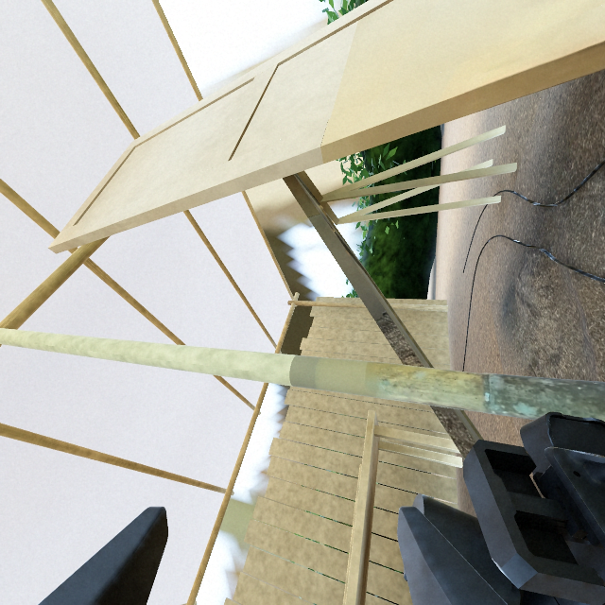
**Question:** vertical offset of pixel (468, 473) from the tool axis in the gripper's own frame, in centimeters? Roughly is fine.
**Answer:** Move 6 cm down.

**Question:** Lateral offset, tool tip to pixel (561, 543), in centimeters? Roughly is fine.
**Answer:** It's 14 cm to the right.

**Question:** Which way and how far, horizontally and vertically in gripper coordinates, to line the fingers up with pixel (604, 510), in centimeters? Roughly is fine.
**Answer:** It's 15 cm to the right and 5 cm down in the gripper's frame.

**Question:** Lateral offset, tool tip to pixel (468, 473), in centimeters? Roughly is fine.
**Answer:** It's 10 cm to the right.

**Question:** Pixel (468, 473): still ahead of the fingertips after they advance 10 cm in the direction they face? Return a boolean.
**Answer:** False

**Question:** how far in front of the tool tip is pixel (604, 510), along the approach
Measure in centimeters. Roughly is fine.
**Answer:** 5 cm more.

